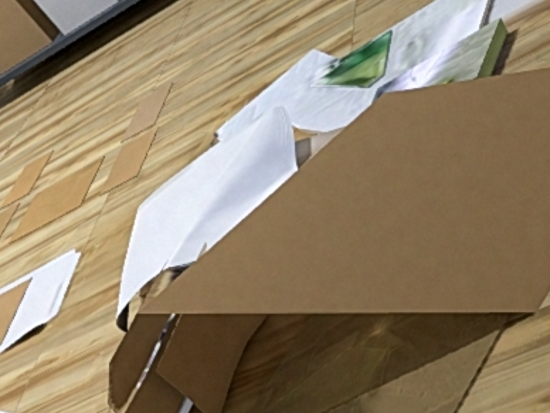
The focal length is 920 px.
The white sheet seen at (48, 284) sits 181 cm from the camera.
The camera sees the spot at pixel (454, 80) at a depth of 138 cm.
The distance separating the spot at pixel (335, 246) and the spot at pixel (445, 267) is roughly 13 cm.
